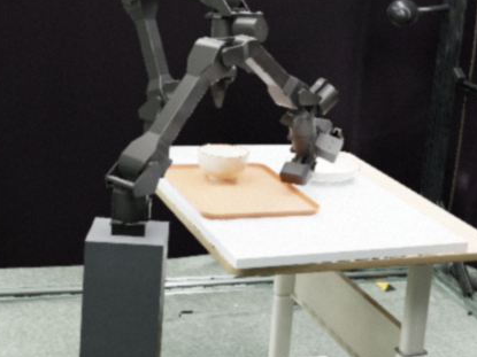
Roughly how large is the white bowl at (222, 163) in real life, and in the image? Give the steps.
Actual size ≈ 11.1 cm
Edge pixels: (197, 162), (248, 162)
Size in pixels = 248 - 197 = 51 px
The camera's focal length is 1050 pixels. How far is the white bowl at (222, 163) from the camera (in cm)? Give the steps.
Depth = focal length * actual size / size in pixels = 1050 * 11.1 / 51 = 228.5 cm
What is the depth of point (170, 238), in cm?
362.1
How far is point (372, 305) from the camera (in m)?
2.374
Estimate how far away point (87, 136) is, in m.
3.380
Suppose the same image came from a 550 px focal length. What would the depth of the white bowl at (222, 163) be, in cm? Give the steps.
Depth = focal length * actual size / size in pixels = 550 * 11.1 / 51 = 119.7 cm
